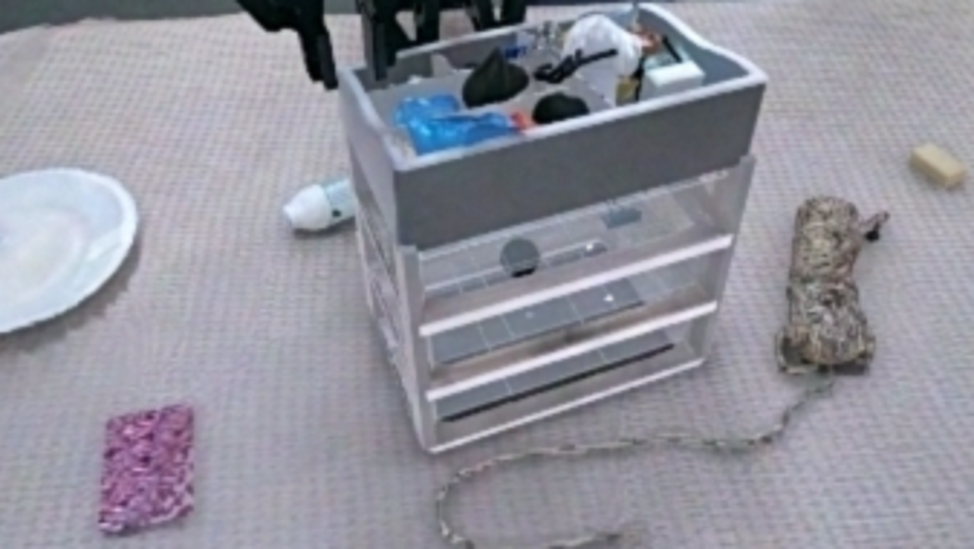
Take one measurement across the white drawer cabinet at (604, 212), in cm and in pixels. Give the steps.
Physical size ~ 27.0 cm
Edge pixels: (361, 261), (751, 183)
Size in pixels = sqrt((751 - 361)**2 + (261 - 183)**2) = 398 px
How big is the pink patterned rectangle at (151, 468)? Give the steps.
Physical size ~ 6.0 cm
Edge pixels: (101, 468), (192, 468)
Size in pixels = 192 - 101 = 91 px
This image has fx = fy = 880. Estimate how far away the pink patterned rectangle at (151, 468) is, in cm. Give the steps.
Depth = focal length * physical size / size in pixels = 880 * 6.0 / 91 = 58.0 cm
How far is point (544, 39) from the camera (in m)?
0.525
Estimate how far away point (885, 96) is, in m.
0.876
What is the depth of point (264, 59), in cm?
94.7
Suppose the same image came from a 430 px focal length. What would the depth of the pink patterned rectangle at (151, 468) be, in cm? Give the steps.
Depth = focal length * physical size / size in pixels = 430 * 6.0 / 91 = 28.4 cm
